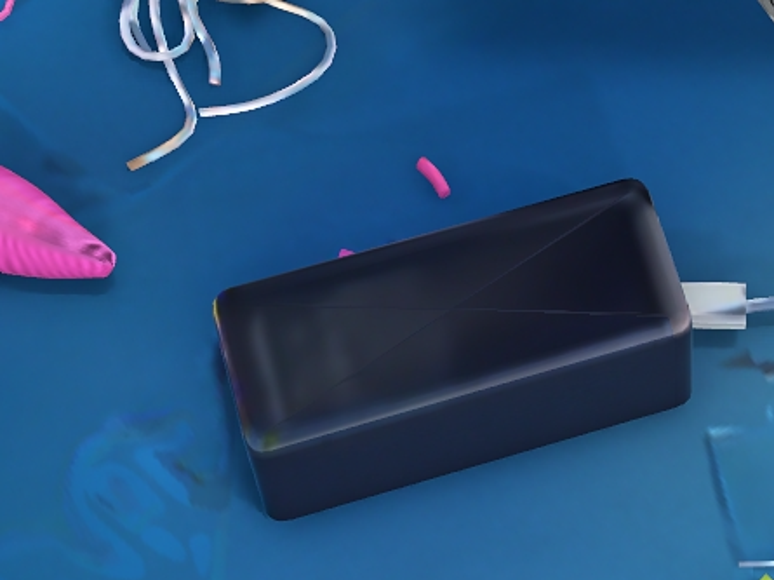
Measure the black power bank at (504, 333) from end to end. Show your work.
Actual size ≈ 13.1 cm
Endpoints: (236, 410), (685, 282)
Size in pixels = √((685 - 236)² + (410 - 282)²) = 467 px
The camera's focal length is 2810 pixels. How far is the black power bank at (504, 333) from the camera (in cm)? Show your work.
Depth = focal length · actual size / size in pixels = 2810 · 13.1 / 467 = 78.8 cm
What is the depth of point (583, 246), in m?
0.80
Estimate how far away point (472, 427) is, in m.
0.80
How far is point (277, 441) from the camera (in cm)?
77.5
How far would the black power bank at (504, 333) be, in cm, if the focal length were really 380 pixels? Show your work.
Depth = focal length · actual size / size in pixels = 380 · 13.1 / 467 = 10.7 cm
